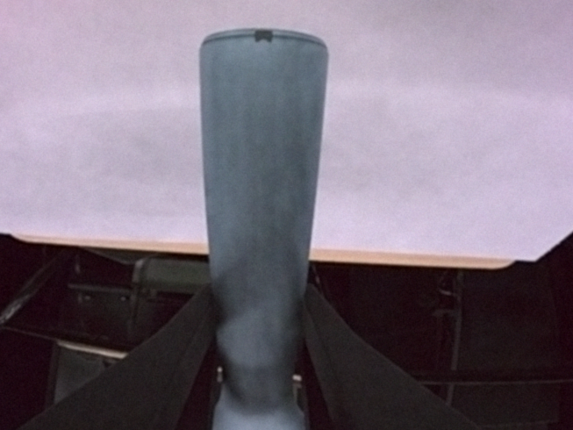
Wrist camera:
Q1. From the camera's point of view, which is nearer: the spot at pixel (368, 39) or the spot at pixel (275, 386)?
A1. The spot at pixel (275, 386).

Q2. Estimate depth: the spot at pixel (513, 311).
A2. 1.36 m.

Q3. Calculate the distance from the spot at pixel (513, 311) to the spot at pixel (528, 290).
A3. 0.11 m.

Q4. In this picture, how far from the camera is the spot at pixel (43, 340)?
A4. 1.28 m.

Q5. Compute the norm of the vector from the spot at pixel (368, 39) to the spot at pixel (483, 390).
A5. 1.42 m.

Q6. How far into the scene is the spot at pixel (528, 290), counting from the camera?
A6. 1.39 m.

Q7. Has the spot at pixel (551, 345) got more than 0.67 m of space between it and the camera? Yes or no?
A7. Yes.

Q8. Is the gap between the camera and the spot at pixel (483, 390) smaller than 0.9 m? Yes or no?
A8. No.

